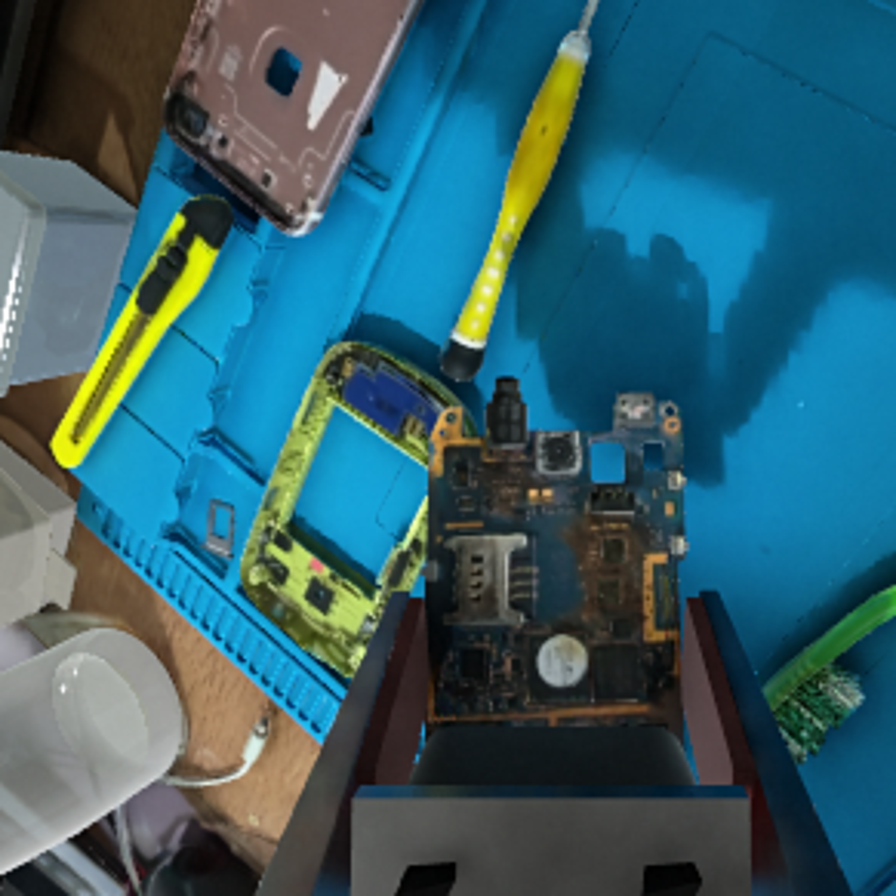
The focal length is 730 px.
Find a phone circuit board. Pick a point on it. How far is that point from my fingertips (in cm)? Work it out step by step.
Where the fingertips would meet: at (555, 648), depth ≈ 14.7 cm
Phone circuit board: at (515, 611), depth ≈ 15.0 cm
Ahead = object depth − fingertip depth = 15.0 − 14.7 = 0.3 cm
Right of the fingertips ≈ -0.8 cm
Down from the fingertips ≈ -0.6 cm
Straight-line distance = √(ahead² + right² + down²) = √(0.3² + (-0.8)² + (-0.6)²) = 1.0 cm
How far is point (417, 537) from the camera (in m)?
0.23
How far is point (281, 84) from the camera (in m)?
0.23
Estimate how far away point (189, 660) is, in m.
0.29
